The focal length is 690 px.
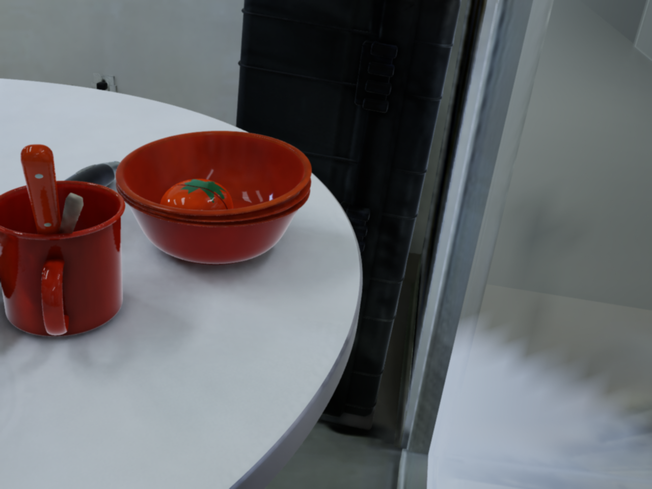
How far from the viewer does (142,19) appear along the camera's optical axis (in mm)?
1808

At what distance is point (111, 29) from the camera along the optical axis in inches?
72.17

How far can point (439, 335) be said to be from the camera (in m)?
1.223

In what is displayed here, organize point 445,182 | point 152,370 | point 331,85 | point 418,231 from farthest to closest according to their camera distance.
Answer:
point 418,231 > point 445,182 > point 331,85 > point 152,370

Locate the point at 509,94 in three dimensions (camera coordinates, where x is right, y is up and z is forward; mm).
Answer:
(272, 222, 1017)

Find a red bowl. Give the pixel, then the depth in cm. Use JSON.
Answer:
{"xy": [245, 175], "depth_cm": 64.5}

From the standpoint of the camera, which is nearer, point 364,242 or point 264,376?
point 264,376

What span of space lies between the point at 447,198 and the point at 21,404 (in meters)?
0.884

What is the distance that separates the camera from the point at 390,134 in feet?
3.737

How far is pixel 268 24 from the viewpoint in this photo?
110.3 cm

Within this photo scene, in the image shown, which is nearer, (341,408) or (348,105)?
(348,105)

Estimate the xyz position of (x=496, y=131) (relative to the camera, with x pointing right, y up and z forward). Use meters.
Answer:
(0.260, 0.173, 1.044)

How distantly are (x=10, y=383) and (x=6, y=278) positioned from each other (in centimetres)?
7.1

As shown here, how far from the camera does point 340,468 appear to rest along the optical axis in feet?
4.444

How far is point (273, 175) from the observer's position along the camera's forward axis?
631 millimetres

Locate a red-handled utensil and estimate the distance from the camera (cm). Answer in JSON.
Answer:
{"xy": [42, 190], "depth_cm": 38.7}

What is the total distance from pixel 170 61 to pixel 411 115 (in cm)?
95.1

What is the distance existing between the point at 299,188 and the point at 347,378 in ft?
2.924

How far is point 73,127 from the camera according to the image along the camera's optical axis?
83.0 centimetres
